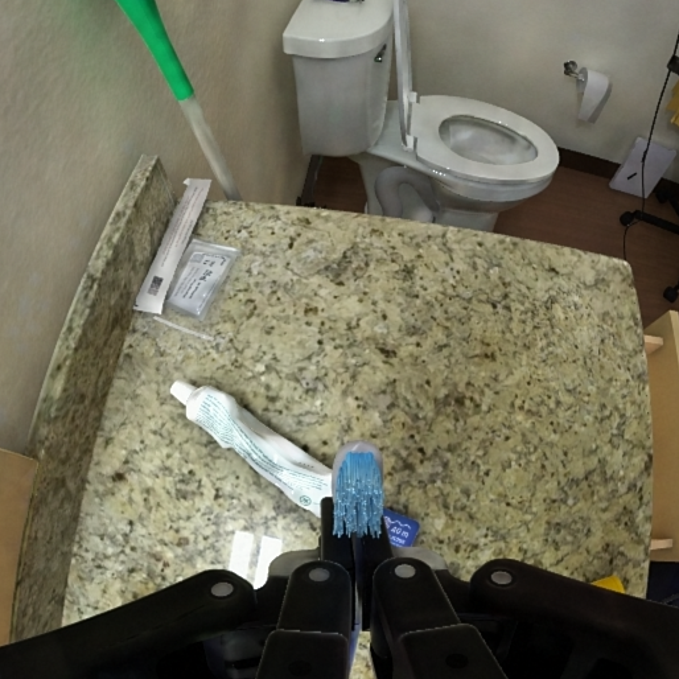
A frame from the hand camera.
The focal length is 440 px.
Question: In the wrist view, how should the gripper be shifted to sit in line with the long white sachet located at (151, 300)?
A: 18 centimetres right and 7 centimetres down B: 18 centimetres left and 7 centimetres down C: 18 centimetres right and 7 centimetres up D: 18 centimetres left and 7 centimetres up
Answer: D: 18 centimetres left and 7 centimetres up

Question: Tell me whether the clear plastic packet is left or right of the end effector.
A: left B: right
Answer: A: left

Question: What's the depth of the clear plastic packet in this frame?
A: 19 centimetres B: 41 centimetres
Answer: B: 41 centimetres

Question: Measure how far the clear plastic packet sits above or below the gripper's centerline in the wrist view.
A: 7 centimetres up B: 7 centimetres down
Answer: A: 7 centimetres up

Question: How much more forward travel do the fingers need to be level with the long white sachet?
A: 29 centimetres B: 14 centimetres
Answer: A: 29 centimetres

